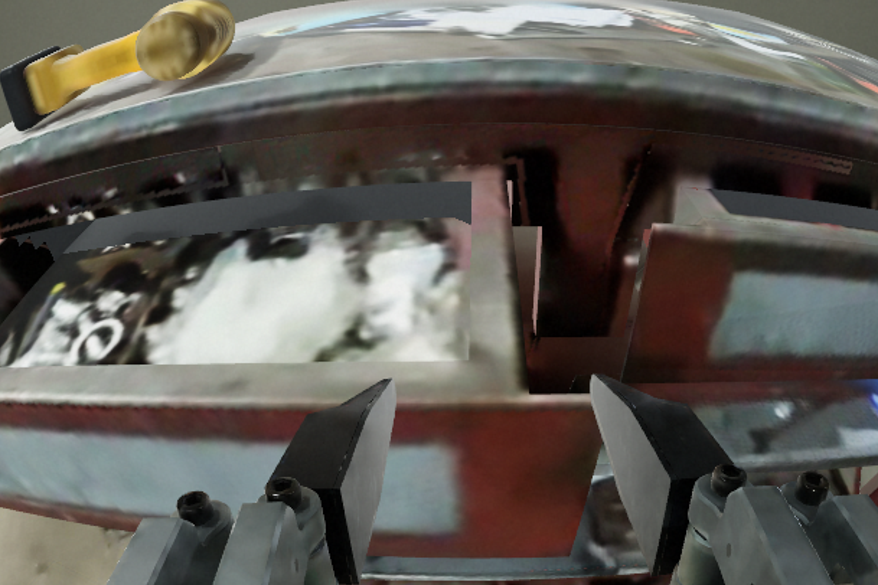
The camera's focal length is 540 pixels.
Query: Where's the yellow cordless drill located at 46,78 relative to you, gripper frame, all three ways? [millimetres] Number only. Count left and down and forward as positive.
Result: [+331, -156, +218]
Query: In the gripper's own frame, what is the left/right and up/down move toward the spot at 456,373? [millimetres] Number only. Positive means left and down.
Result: [+11, +22]
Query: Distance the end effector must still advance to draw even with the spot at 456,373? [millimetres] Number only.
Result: 60
